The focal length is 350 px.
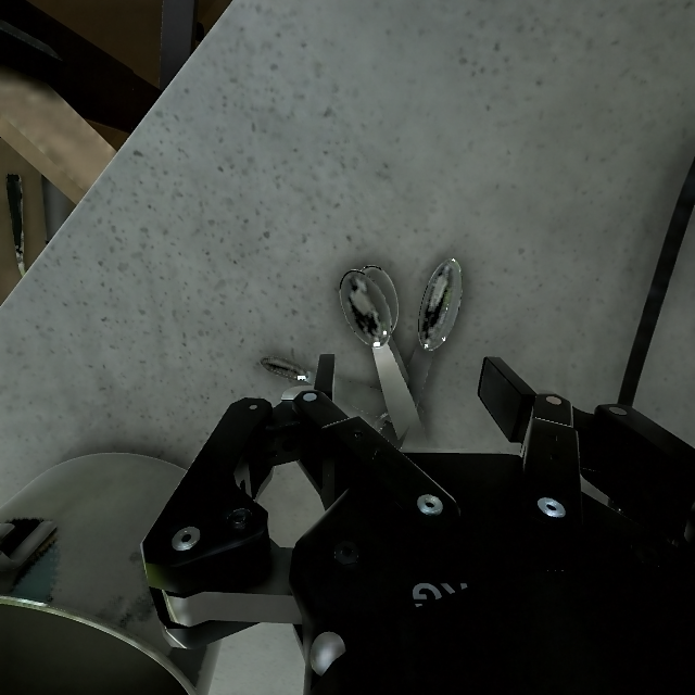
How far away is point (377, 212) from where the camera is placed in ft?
0.59

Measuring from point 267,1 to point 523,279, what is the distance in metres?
0.18

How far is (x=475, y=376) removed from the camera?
21.7cm

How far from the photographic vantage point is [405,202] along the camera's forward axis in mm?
180

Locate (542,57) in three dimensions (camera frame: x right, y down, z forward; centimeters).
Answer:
(8.8, -13.2, 15.7)

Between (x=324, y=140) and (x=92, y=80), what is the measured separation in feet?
2.21

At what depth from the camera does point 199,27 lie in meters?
0.85

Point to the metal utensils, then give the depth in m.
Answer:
(439, 311), 0.197 m

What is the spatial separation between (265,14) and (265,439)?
0.18 m

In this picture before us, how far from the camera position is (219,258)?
0.623 feet

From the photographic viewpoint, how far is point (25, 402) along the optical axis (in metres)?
0.22

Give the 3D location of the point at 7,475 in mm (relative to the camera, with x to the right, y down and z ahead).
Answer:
(-240, 90, 245)

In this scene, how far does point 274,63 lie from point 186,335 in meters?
0.14

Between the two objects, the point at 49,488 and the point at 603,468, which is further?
the point at 49,488

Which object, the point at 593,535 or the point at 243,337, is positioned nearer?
the point at 593,535

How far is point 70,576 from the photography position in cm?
15.3

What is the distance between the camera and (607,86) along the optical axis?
161 mm

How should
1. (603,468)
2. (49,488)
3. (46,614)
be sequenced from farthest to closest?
(46,614), (49,488), (603,468)
